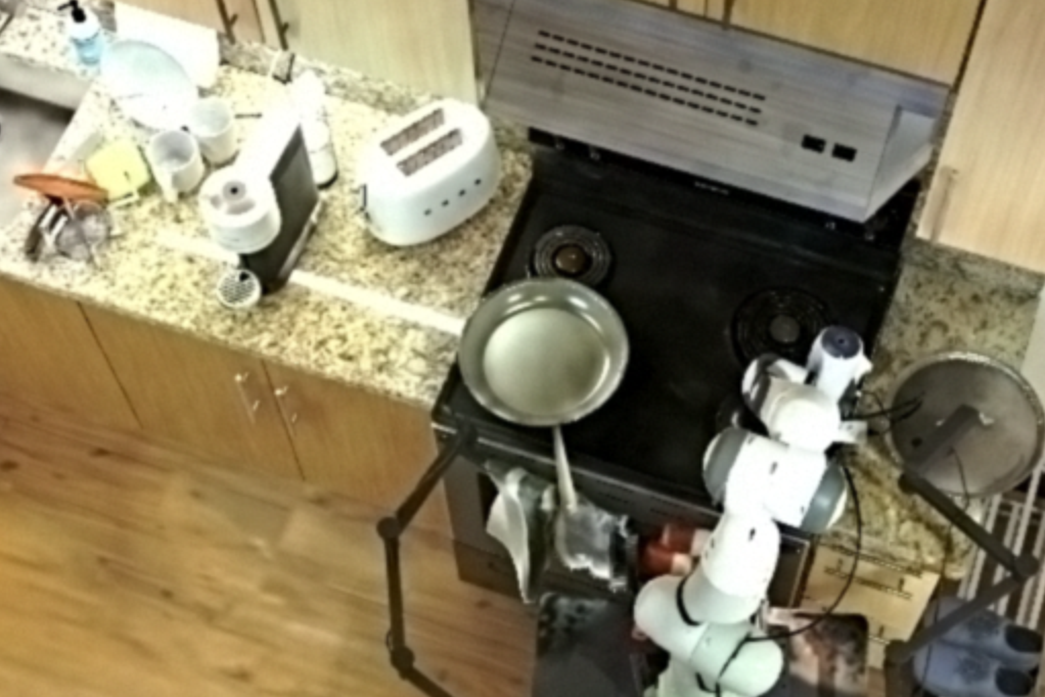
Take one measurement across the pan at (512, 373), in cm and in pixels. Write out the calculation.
Actual size: about 28.2 cm
Edge pixels: (509, 420), (625, 333)
Size in pixels = sqrt((625 - 509)^2 + (420 - 333)^2) = 145 px
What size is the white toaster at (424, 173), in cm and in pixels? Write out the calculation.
Actual size: about 30.1 cm
Edge pixels: (358, 207), (494, 139)
Size in pixels = sqrt((494 - 358)^2 + (207 - 139)^2) = 152 px
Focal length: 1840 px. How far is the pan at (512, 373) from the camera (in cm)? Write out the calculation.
Depth = focal length * actual size / size in pixels = 1840 * 28.2 / 145 = 357.8 cm
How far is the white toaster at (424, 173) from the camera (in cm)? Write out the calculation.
Depth = focal length * actual size / size in pixels = 1840 * 30.1 / 152 = 364.4 cm
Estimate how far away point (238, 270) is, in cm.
357.1
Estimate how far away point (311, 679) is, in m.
4.20
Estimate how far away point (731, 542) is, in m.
2.71
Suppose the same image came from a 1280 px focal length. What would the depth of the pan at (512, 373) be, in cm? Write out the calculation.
Depth = focal length * actual size / size in pixels = 1280 * 28.2 / 145 = 248.9 cm
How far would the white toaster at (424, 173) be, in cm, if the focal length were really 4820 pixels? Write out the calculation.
Depth = focal length * actual size / size in pixels = 4820 * 30.1 / 152 = 954.5 cm
